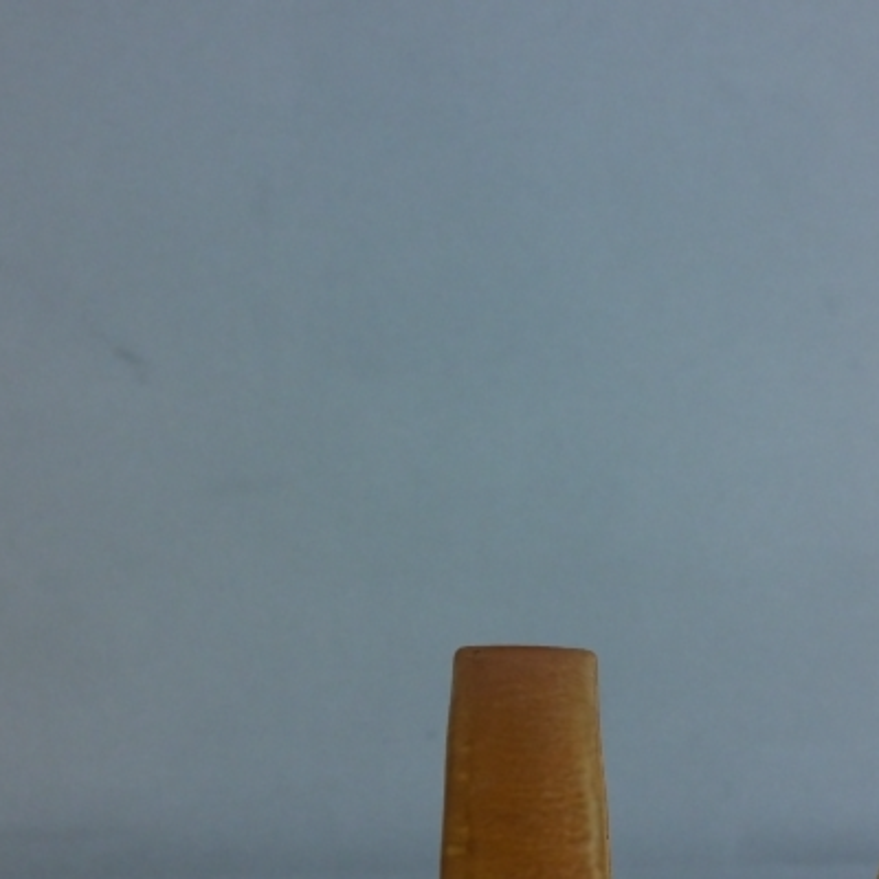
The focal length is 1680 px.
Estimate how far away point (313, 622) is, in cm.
50.1
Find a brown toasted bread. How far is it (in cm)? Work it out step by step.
Position in the image: (513, 737)
Edge pixels: (443, 762), (604, 762)
Span in pixels = 604 − 443 = 161 px
Actual span ≈ 1.8 cm
Depth = focal length × actual span ÷ span in pixels = 1680 × 1.8 ÷ 161 = 18.8 cm
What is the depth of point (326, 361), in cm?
46.9
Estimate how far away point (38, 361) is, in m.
0.468
